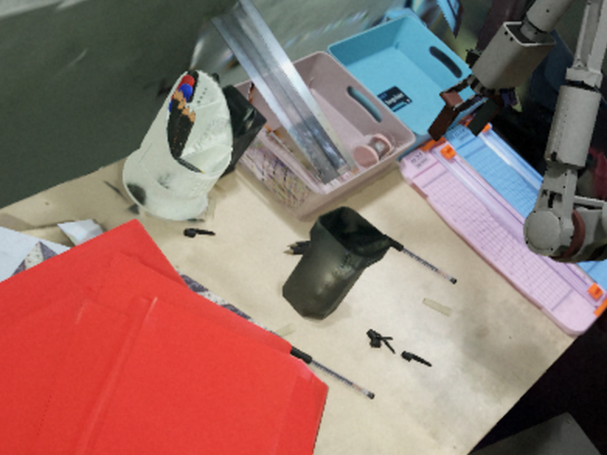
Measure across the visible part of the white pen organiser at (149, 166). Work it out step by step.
Physical span ~ 19.0 cm
Edges: (148, 211), (223, 93)
Span in the image = sqrt((223 - 148)**2 + (211 - 93)**2) = 140 px
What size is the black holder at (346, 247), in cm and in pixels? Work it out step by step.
Physical span ~ 15.6 cm
Edges: (290, 304), (366, 220)
Span in the image = sqrt((366 - 290)**2 + (304 - 220)**2) = 113 px
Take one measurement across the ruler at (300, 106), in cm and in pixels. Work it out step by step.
Physical span ~ 30.5 cm
Edges: (236, 9), (345, 172)
Span in the image = sqrt((345 - 236)**2 + (172 - 9)**2) = 196 px
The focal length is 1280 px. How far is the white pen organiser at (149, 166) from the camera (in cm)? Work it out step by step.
Depth = focal length * physical span / span in the image = 1280 * 19.0 / 140 = 173.7 cm
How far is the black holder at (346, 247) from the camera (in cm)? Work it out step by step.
Depth = focal length * physical span / span in the image = 1280 * 15.6 / 113 = 176.7 cm
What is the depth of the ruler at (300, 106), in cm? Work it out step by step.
Depth = focal length * physical span / span in the image = 1280 * 30.5 / 196 = 199.2 cm
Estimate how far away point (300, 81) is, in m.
2.02
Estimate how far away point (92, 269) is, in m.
1.49
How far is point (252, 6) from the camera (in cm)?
201.6
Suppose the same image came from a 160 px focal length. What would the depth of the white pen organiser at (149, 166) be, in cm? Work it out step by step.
Depth = focal length * physical span / span in the image = 160 * 19.0 / 140 = 21.7 cm
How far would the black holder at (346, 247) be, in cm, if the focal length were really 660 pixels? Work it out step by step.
Depth = focal length * physical span / span in the image = 660 * 15.6 / 113 = 91.1 cm
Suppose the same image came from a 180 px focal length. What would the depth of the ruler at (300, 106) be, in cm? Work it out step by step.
Depth = focal length * physical span / span in the image = 180 * 30.5 / 196 = 28.0 cm
